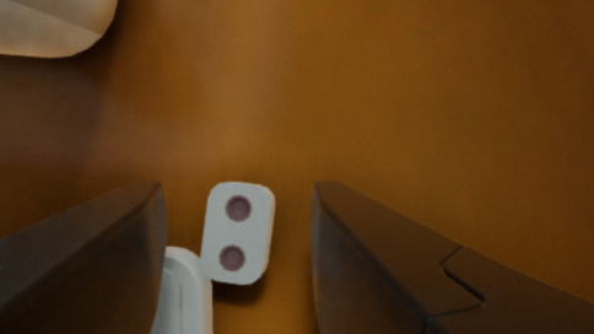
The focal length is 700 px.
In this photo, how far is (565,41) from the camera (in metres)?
0.122

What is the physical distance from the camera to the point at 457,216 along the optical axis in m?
0.123

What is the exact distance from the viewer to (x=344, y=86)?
12.4cm

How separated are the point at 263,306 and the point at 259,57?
1.76 inches

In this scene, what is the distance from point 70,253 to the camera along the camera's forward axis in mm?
66

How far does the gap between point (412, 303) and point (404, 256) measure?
0.012 metres

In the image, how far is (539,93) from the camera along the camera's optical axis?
122 mm

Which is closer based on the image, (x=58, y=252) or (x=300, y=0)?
(x=58, y=252)

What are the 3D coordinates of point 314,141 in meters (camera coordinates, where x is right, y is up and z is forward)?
(0.003, 0.004, 0.124)

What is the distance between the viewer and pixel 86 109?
12.7 cm

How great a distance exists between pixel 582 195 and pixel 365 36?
4.6 centimetres

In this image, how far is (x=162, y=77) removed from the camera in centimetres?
12.6

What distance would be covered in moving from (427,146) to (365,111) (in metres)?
0.013

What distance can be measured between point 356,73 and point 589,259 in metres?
0.051

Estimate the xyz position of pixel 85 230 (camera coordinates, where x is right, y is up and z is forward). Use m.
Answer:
(-0.023, -0.007, 0.074)

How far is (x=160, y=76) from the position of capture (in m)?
0.126

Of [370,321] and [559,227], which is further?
[559,227]

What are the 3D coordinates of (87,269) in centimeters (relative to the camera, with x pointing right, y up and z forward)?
(-2.1, -1.0, 6.9)

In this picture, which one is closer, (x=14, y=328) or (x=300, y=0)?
(x=14, y=328)

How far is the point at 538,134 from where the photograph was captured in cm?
12.2

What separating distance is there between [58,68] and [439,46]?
69 millimetres
